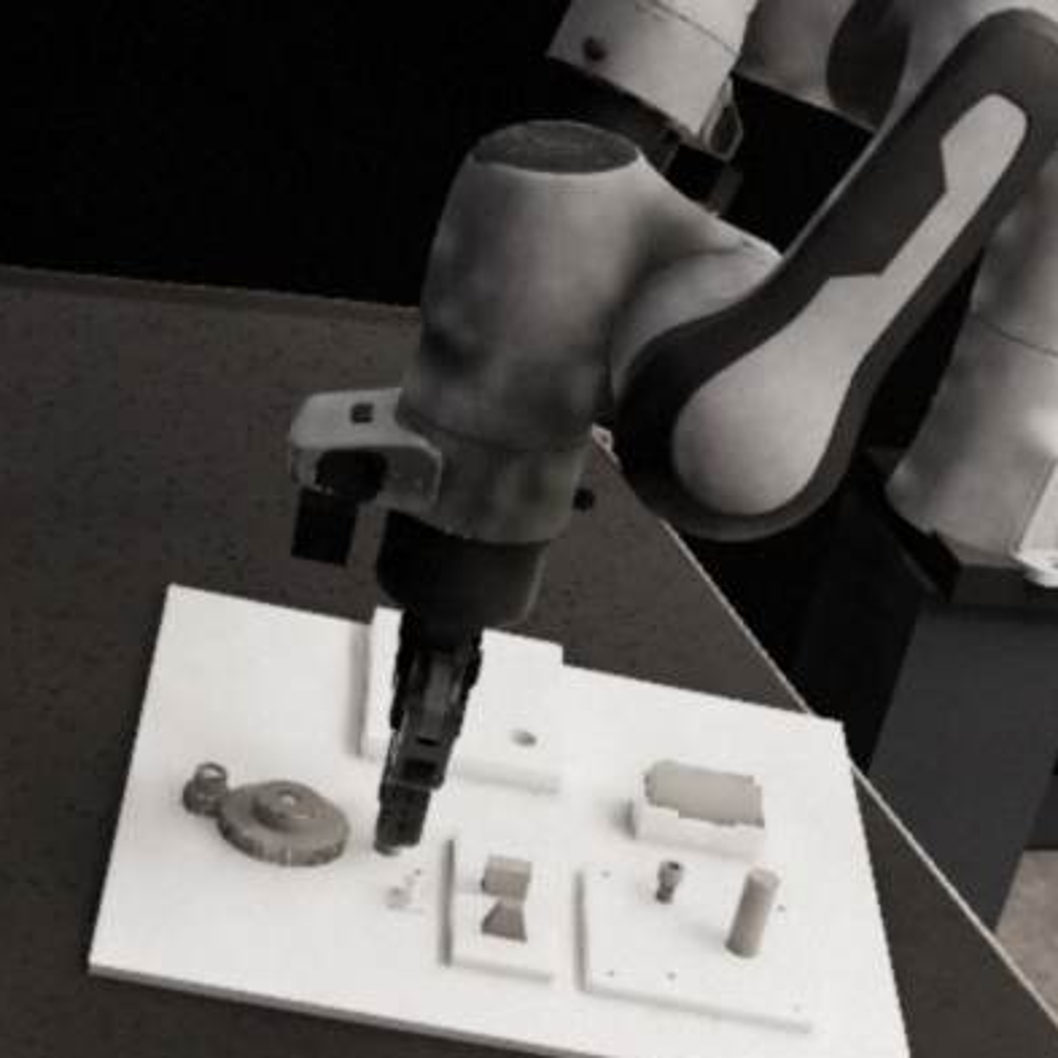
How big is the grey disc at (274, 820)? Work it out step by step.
Real span: about 6.2 cm
Edges: (219, 810), (347, 835)
Span in the image = sqrt((347 - 219)^2 + (835 - 810)^2) = 130 px
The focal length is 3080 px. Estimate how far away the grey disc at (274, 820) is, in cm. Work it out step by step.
Depth = focal length * real span / span in the image = 3080 * 6.2 / 130 = 146.9 cm
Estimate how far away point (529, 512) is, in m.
1.380
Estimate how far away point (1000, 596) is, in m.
1.981
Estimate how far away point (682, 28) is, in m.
1.555
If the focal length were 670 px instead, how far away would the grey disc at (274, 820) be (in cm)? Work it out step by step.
Depth = focal length * real span / span in the image = 670 * 6.2 / 130 = 32.0 cm
